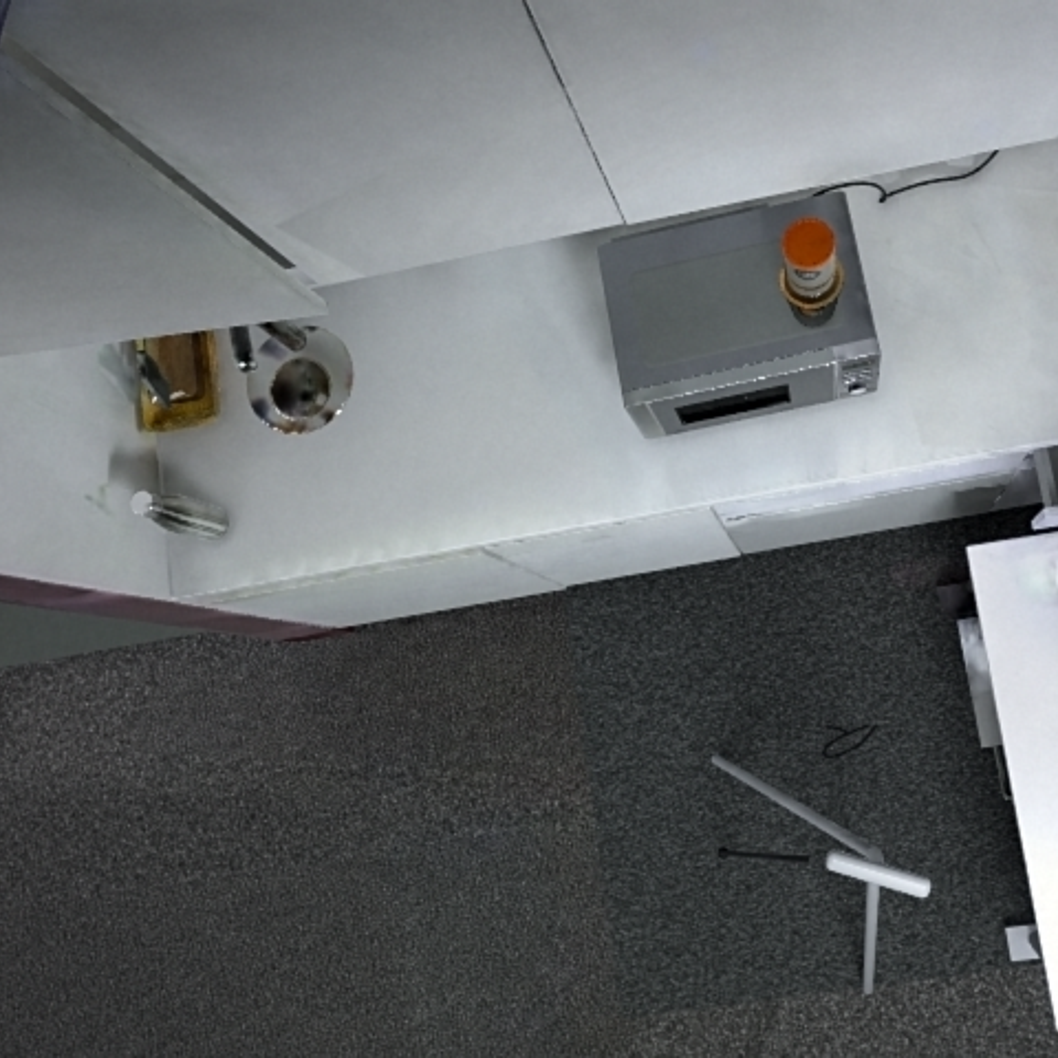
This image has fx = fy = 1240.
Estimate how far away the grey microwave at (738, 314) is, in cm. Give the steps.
Physical size ≈ 43.2 cm
Endpoints: (612, 341), (865, 288)
Size in the image = sqrt((865 - 612)^2 + (341 - 288)^2) = 258 px
Depth = focal length * physical size / size in the image = 1240 * 43.2 / 258 = 207.6 cm
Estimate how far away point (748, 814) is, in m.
3.081
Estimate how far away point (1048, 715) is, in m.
2.326
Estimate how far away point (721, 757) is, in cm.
308.6
